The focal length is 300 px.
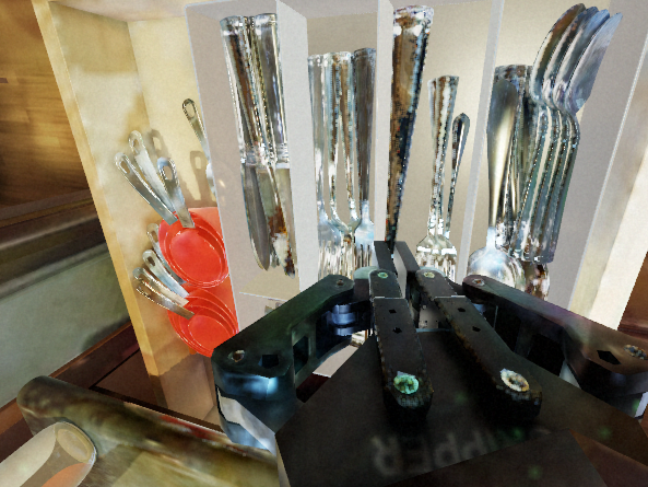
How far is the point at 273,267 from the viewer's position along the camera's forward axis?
0.336 metres

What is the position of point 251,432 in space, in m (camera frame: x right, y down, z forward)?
(-0.018, 0.049, 0.085)

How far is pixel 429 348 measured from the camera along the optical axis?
9.1cm

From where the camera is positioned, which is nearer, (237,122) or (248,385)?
(248,385)

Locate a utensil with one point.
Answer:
(515, 74)

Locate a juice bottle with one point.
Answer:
(50, 453)

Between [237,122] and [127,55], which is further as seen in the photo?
[127,55]

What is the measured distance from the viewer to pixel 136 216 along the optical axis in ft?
1.102

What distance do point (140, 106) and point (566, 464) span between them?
1.296 feet

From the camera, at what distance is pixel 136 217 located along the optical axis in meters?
0.336

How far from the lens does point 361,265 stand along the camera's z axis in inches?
11.79

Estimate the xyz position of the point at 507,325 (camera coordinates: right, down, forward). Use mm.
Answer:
(72, 31, 115)

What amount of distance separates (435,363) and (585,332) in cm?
4.9

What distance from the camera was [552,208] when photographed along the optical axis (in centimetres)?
20.6

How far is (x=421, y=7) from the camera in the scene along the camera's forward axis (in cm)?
12.0

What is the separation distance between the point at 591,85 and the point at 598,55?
0.74 inches

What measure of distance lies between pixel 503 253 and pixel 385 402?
198 millimetres

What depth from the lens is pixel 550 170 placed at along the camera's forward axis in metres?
0.197

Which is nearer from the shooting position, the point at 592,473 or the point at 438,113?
the point at 592,473
